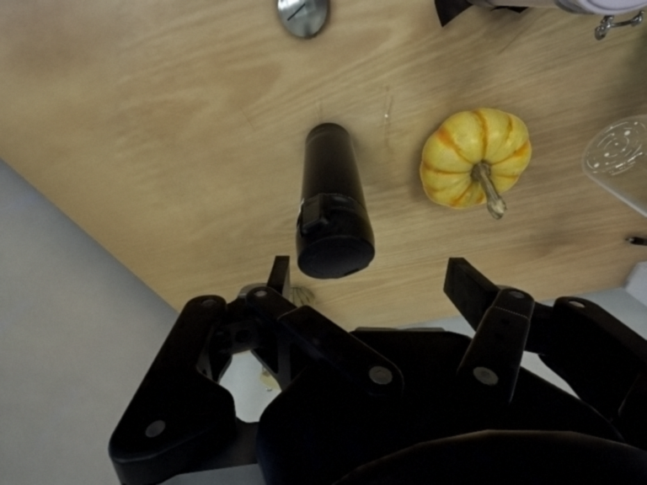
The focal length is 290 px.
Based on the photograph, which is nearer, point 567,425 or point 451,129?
point 567,425

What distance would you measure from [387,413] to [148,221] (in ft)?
1.663

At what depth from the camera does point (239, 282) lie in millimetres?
567

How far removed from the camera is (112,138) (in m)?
0.379

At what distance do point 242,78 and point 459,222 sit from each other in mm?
384

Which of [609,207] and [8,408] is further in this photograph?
[609,207]

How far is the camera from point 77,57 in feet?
1.048

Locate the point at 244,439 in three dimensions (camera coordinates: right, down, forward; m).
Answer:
(-0.018, 0.046, 0.067)

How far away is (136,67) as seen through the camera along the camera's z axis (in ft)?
1.070

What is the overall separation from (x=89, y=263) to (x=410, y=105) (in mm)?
585

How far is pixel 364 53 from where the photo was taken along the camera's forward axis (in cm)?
31.9

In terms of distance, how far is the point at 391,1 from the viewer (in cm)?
29.0

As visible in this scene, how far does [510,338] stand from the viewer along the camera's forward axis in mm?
81

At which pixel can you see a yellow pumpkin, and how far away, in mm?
(473,141), 317 mm

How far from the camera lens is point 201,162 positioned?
0.402 meters

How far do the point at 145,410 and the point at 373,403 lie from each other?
51 mm

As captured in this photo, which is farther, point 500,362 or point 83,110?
point 83,110

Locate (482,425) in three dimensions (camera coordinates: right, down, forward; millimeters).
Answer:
(35, 41, 64)
